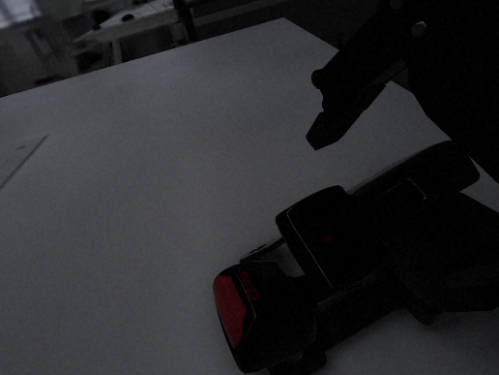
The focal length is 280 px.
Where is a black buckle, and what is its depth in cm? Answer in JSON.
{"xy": [352, 242], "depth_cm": 14.9}
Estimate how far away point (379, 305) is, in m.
0.156
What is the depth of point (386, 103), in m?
0.333
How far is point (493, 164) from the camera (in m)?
0.069
